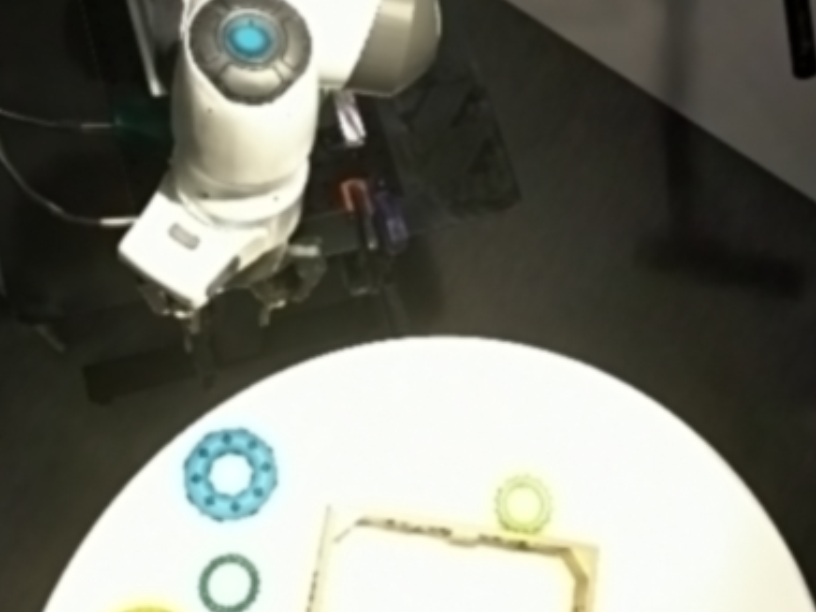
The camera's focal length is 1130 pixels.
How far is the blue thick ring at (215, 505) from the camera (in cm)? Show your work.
Real size ~ 9.4 cm
Edges: (184, 480), (276, 469)
Apparent size = sqrt((276 - 184)**2 + (480 - 469)**2) = 93 px
Distance from the camera = focal length * real size / apparent size = 1130 * 9.4 / 93 = 114.2 cm
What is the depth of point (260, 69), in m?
0.631
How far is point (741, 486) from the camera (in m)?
1.359
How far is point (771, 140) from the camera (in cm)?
266.8
